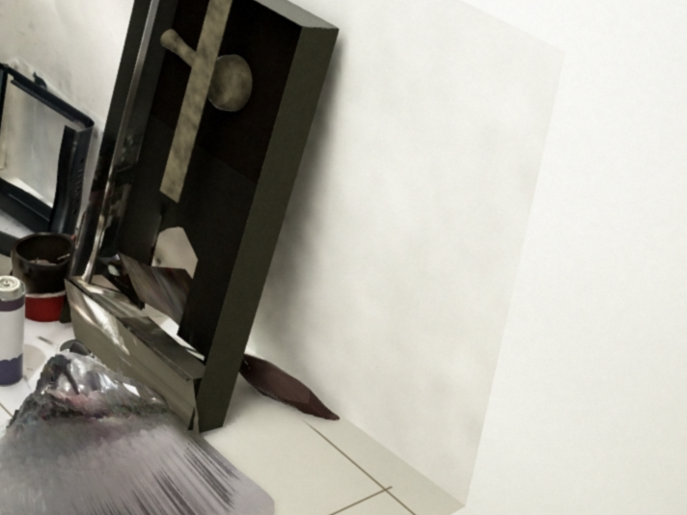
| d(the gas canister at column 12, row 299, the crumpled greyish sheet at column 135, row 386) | 24 centimetres. |
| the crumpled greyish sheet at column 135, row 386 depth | 265 centimetres. |
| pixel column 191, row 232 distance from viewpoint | 271 centimetres. |
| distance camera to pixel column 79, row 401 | 260 centimetres. |
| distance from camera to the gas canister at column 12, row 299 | 261 centimetres. |
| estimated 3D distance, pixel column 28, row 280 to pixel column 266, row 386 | 46 centimetres. |
